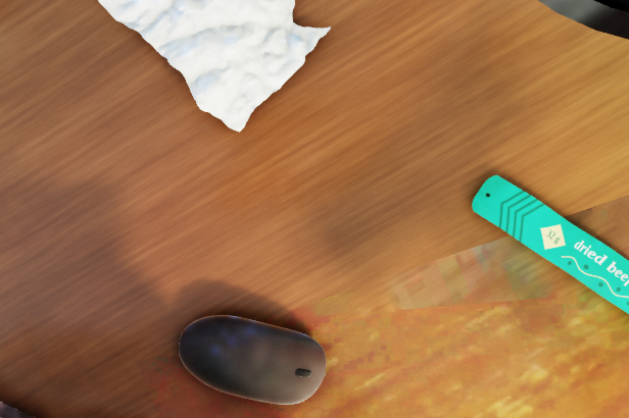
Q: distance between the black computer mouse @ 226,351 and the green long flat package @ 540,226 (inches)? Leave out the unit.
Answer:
10.1
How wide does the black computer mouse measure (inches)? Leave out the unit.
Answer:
2.5
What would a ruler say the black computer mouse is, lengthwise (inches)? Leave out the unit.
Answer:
4.6
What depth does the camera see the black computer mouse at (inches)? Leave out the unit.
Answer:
17.8
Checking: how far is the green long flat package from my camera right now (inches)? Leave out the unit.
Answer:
17.6
